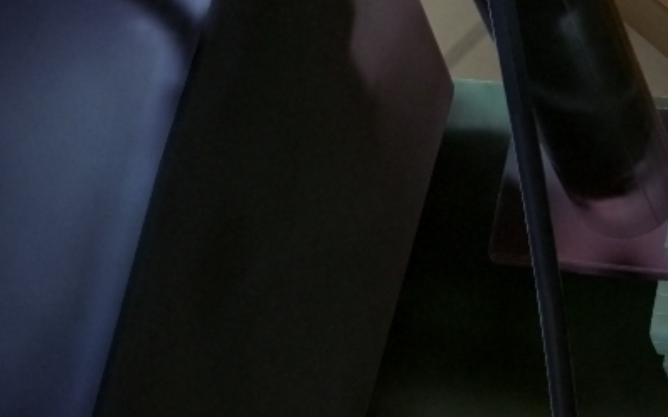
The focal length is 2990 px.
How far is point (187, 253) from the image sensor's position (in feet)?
2.140

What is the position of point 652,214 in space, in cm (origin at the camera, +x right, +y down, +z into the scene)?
(8.3, 0.2, 78.0)

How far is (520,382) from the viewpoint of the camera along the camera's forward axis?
31.05 inches

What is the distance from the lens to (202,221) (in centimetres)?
65.9

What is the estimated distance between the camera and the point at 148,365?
639 mm

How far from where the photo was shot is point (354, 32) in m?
0.733

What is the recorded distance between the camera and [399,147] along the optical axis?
78.1cm

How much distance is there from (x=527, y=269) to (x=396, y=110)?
62 mm

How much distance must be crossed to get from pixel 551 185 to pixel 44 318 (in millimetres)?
215

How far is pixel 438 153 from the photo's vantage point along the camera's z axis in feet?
2.693

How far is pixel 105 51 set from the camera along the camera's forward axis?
2.116 feet

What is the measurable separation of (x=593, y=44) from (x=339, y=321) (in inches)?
4.28

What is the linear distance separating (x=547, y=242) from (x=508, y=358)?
0.210 meters

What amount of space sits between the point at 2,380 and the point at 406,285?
8.15 inches

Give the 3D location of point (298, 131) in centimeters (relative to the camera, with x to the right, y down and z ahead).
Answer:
(-0.8, -1.8, 70.8)

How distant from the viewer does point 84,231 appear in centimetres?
62.9

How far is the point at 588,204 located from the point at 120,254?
0.604 ft

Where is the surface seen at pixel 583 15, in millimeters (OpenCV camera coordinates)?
(57, -44, 682)
